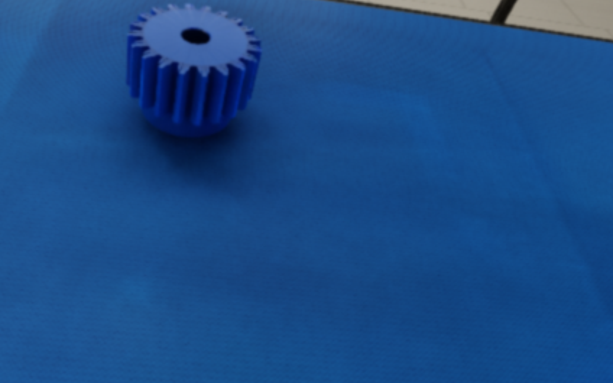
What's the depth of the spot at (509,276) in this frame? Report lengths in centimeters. about 26.6 cm
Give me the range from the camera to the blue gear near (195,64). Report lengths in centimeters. about 24.1 cm
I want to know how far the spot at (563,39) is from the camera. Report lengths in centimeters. about 46.0 cm
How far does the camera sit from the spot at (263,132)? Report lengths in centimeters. about 29.3 cm
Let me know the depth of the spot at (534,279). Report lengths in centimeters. about 26.9 cm
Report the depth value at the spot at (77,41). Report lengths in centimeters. about 30.9 cm
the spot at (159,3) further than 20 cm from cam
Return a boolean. true
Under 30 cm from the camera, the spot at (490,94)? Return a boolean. false
